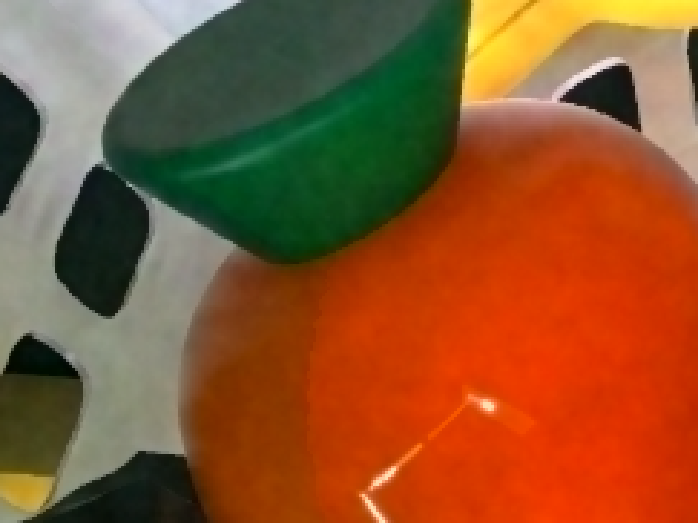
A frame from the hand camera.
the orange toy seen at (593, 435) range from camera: 9 cm
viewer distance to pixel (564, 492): 9 cm
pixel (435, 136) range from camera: 10 cm
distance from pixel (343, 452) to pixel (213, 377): 1 cm
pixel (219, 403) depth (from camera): 10 cm
